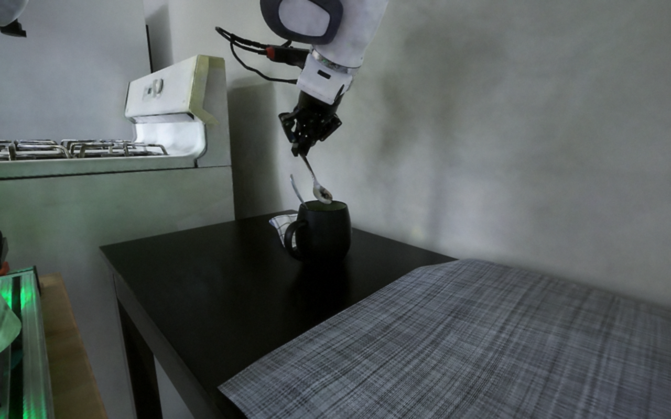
The depth of the black cup at pixel x=328, y=246 is 22 inches.
Measured from the camera, the spoon at pixel x=324, y=194 is 25 inches away.
Between the burner grate at pixel x=68, y=155 and the surface at x=435, y=395, the one that comes first in depth is the surface at x=435, y=395.
Seen from the camera, the surface at x=637, y=328 lies at a depth of 14 inches.
Seen from the camera, the surface at x=301, y=28 lies further off than the surface at x=595, y=397 by about 7 inches.
The image puts the surface at x=527, y=360 at a depth of 13 inches.
